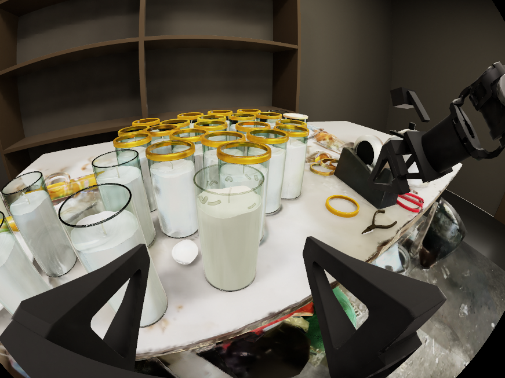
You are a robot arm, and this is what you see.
Teleop question: on the wrist feed, do I drive up or down to aim at the surface at (429, 155)?
That's a move up.
Teleop question: on the wrist feed, do I drive up or down to aim at the surface at (464, 149)?
That's a move up.
How much approach distance remains between the fingertips and the gold ring @ (331, 210)?
22.7 centimetres from the fingertips.
For alignment with the gold ring @ (331, 210), what lateral step should the arm take?
That's 20.6 centimetres to the right.
